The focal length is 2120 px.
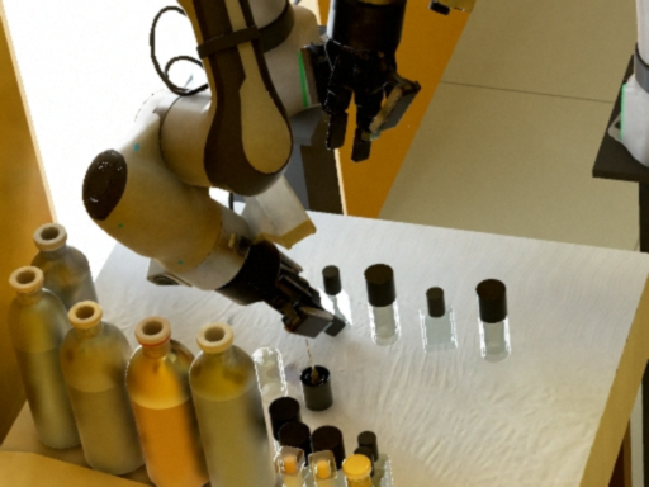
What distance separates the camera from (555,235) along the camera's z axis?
3656 millimetres

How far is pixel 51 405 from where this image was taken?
2.192 m

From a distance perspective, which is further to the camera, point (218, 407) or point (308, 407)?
point (308, 407)

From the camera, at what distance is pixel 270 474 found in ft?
7.016

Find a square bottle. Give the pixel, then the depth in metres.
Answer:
(331, 303), 2.290 metres

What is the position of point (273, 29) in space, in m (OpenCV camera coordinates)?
(-0.061, -0.256, 2.537)

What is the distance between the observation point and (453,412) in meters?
2.213

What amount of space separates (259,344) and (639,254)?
437 mm

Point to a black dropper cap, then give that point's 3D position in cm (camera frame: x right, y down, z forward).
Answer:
[320,376], at (-0.5, 14.0, 223.3)

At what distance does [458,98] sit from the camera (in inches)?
156.80

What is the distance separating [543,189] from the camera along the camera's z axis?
3753 millimetres

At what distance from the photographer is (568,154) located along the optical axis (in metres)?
3.820

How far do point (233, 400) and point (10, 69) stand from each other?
514mm

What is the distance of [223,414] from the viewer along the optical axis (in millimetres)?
2053

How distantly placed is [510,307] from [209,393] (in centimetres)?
43.1

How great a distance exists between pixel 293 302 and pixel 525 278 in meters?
0.283

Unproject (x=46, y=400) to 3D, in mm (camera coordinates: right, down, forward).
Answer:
(-287, 161, 2187)

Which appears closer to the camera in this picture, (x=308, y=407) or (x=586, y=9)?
(x=308, y=407)

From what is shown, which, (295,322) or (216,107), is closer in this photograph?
(216,107)
